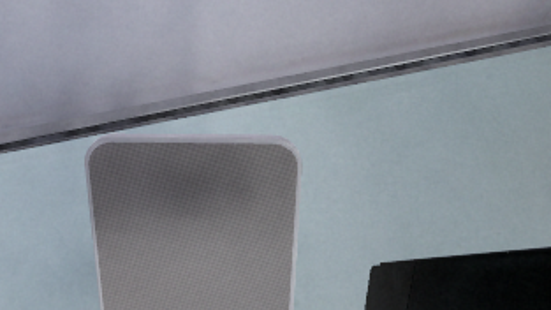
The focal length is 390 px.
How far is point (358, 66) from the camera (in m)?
0.32
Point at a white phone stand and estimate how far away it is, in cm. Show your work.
Location: (189, 201)
Endpoints: (96, 273), (295, 273)
Span in the image = 295 - 96 = 199 px
Real span ≈ 6.3 cm
Distance = focal length × real span / span in the image = 390 × 6.3 / 199 = 12.3 cm
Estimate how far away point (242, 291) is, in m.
0.13
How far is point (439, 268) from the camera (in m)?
0.05
